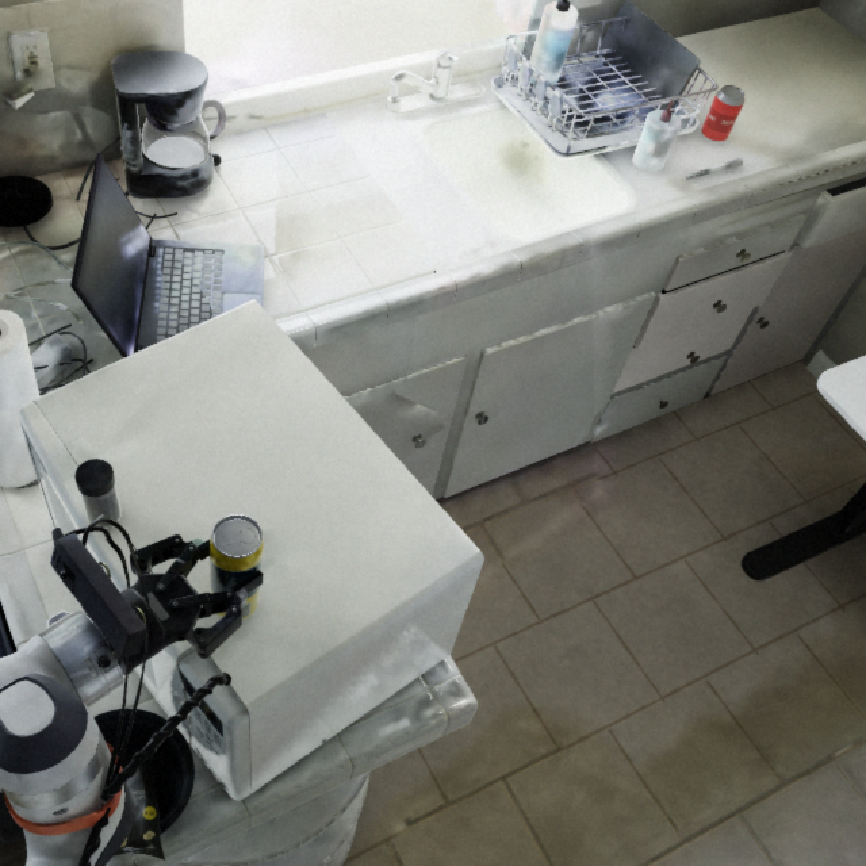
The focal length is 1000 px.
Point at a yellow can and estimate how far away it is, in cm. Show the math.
Position in the image: (238, 551)
Opposite edges: (209, 553), (263, 553)
Span in pixels = 263 - 209 = 54 px
Actual span ≈ 5.6 cm
Depth = focal length × actual span / span in pixels = 1000 × 5.6 / 54 = 103.7 cm
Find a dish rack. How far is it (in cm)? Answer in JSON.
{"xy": [591, 94], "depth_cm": 240.4}
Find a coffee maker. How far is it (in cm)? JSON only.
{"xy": [152, 85], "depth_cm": 187.7}
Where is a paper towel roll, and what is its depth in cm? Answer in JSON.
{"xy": [3, 384], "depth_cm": 143.3}
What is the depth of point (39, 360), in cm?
173.3
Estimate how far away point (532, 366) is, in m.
2.370
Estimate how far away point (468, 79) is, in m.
2.398
